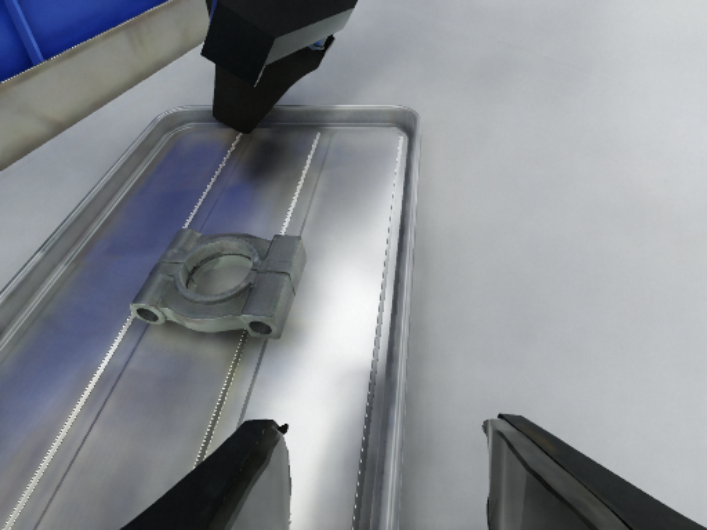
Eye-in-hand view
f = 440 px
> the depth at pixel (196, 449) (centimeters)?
Depth: 12.3 cm.
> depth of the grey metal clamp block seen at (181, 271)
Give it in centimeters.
It's 15.3 cm away.
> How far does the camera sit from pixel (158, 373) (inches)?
Looks like 5.6 in.
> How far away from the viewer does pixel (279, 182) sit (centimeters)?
Depth: 20.9 cm.
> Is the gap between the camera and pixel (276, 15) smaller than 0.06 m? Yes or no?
No.
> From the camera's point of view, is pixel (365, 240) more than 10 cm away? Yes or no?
Yes.
